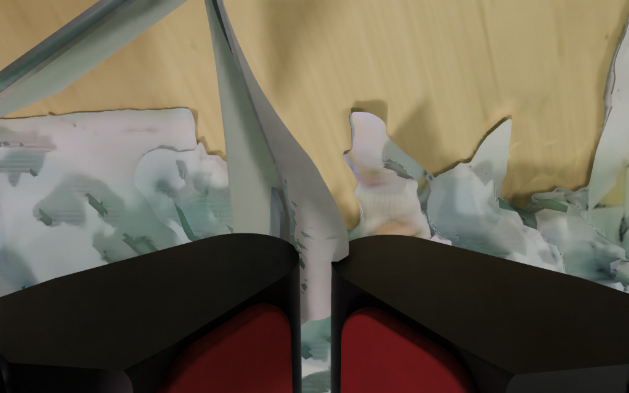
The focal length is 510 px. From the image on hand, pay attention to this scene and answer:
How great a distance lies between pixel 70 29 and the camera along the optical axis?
0.312 ft

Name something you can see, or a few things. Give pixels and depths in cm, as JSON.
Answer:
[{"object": "fabric strip", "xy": [253, 144], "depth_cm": 14.0}]

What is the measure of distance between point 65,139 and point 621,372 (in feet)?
0.821

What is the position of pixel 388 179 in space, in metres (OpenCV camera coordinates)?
(0.038, -0.009, 0.265)

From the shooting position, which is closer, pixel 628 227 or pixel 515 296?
pixel 515 296

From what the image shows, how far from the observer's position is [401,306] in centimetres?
8.3

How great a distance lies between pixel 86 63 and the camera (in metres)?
0.157

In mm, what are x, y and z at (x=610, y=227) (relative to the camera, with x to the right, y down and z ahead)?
(189, 20, 327)

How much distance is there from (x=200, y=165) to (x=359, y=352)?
196mm

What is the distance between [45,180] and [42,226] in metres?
0.023

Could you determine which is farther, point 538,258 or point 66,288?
point 538,258

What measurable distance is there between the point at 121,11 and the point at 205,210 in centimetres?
17.0

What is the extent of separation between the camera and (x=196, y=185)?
272mm

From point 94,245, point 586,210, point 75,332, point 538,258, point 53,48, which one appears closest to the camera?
point 75,332

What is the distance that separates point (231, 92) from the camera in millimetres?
146

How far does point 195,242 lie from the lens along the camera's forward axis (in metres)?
0.107

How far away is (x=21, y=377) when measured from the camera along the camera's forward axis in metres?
0.071

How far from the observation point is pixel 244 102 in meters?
0.136
